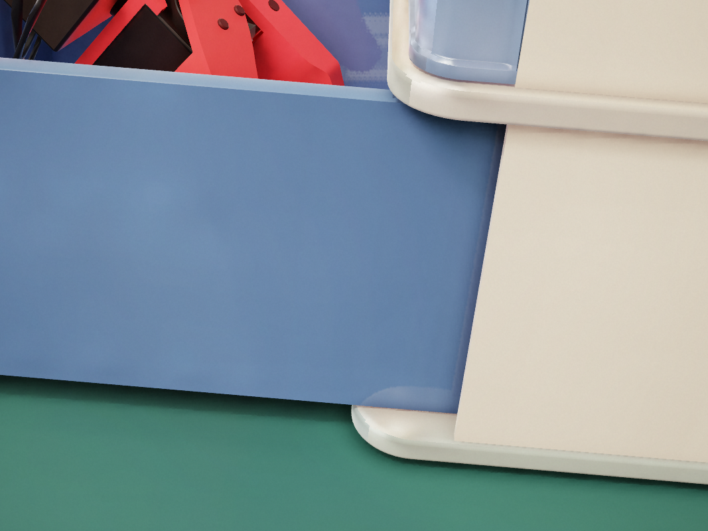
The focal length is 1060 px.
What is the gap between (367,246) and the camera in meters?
0.19

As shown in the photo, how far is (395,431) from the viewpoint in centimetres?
20.9

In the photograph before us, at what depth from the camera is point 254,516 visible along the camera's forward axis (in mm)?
198

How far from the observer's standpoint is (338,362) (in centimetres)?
20.8

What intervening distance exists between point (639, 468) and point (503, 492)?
0.089ft

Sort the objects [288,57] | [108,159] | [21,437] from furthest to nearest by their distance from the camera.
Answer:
[288,57], [21,437], [108,159]

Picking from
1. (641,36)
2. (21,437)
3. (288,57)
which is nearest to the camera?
(641,36)

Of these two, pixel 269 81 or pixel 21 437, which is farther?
pixel 21 437

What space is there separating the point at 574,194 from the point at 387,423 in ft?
0.21

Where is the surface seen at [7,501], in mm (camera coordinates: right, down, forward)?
(-64, 44, 197)

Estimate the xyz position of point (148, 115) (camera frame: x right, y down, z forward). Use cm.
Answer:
(-3.5, -2.5, 17.8)

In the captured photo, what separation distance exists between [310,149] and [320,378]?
5.2cm

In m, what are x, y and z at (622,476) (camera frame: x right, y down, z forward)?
(0.053, 0.042, 0.211)

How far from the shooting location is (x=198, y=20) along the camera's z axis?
0.717ft

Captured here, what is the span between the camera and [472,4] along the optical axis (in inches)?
6.33

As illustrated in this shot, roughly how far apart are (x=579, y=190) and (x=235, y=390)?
0.08 m

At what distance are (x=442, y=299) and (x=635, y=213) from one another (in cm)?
3.9

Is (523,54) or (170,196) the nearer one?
(523,54)

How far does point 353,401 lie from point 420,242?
0.04m

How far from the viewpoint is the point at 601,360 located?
196mm

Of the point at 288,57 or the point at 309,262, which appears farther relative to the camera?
the point at 288,57

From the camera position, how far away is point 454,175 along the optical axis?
183 mm

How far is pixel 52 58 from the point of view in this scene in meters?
0.30
